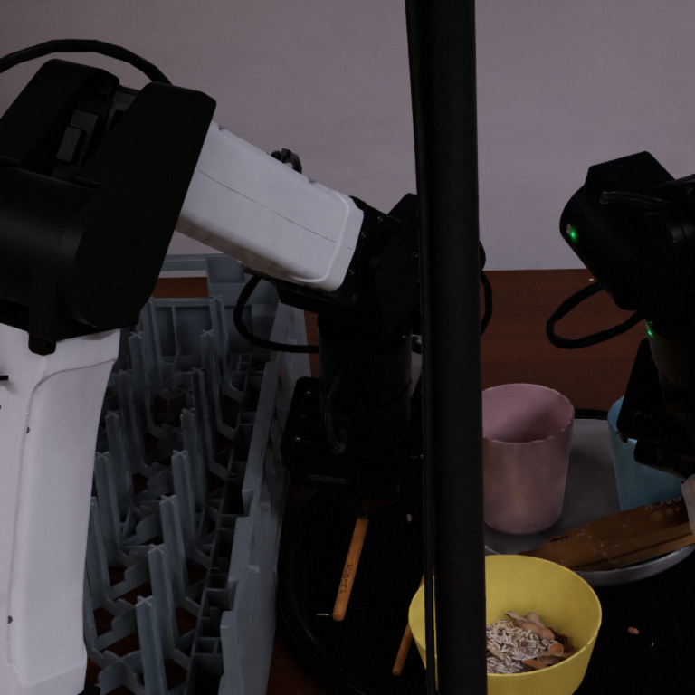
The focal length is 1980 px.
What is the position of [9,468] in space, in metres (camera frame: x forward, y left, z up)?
(0.944, 0.161, -0.058)

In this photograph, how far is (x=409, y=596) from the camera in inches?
52.07

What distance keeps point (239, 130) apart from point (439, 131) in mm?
900

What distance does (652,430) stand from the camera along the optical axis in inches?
44.80

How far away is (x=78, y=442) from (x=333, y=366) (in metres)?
0.26

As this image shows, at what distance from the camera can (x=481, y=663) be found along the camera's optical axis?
924 mm

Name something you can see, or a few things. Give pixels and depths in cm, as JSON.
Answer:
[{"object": "wooden chopstick", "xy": [360, 526], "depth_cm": 132.2}]

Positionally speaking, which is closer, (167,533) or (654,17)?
(167,533)

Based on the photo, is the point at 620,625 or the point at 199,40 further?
the point at 199,40

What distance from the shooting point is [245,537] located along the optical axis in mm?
1226

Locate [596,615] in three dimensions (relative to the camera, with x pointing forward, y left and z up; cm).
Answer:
(122.4, -15.4, -16.6)

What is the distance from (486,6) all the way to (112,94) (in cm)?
66.5

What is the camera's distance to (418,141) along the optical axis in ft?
2.54

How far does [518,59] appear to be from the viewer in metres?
1.61

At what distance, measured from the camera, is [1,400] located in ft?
3.08

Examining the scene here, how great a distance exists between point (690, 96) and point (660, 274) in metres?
0.65

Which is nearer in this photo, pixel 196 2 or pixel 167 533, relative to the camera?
pixel 167 533

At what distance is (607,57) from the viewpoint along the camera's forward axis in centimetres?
160.5
